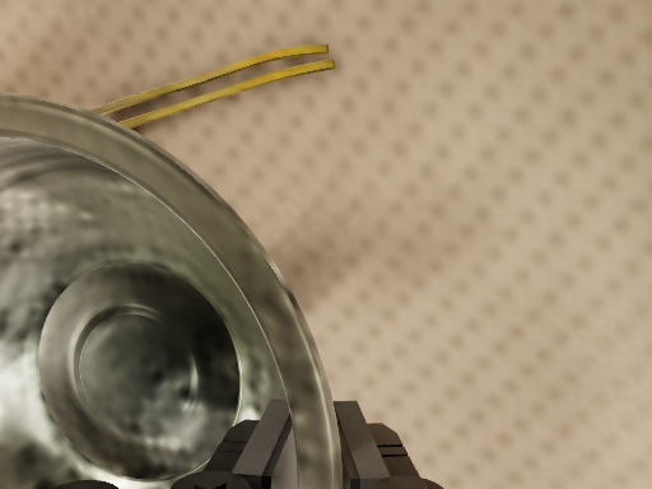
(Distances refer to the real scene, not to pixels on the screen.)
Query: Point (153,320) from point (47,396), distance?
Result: 4.0cm
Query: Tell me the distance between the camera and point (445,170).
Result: 23.5cm
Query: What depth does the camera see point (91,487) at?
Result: 10.6cm
